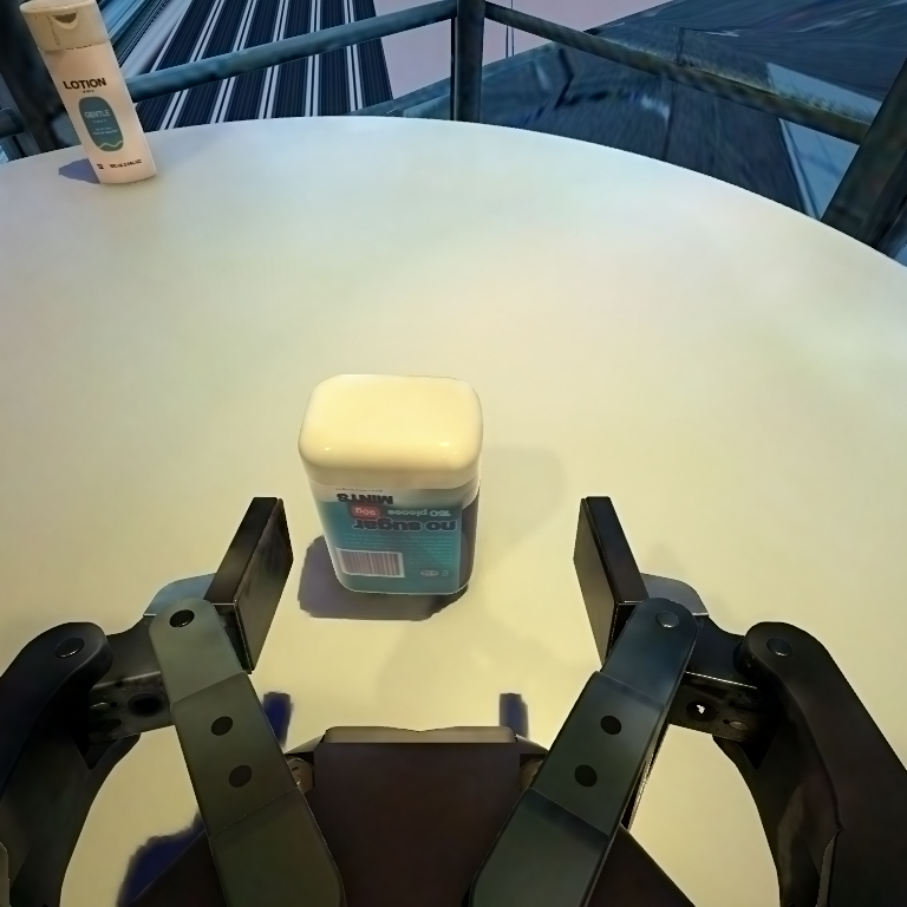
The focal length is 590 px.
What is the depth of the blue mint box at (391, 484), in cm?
19.0
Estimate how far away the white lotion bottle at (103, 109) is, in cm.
42.8
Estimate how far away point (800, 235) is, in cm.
44.0
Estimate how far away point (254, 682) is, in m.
0.225
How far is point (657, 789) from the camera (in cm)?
20.4
